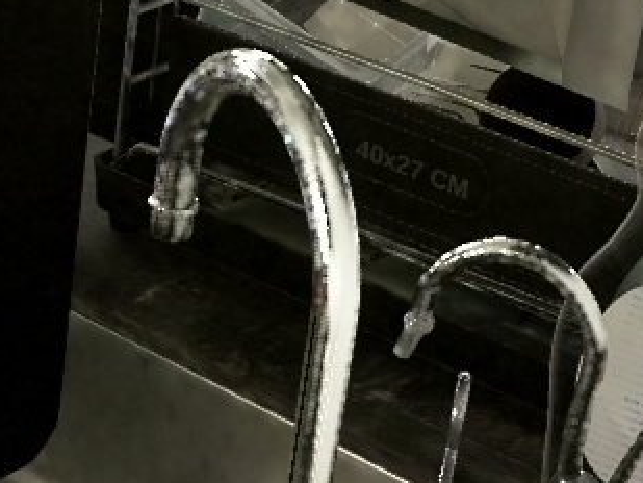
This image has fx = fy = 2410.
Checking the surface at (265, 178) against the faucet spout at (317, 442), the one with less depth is the faucet spout at (317, 442).
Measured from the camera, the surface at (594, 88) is 0.89 m away.
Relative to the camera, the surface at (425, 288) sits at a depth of 1.16 m.
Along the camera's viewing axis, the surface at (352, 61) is 1.32 m out.
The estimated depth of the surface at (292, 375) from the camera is 1.33 m.
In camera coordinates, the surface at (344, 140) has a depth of 1.34 m.
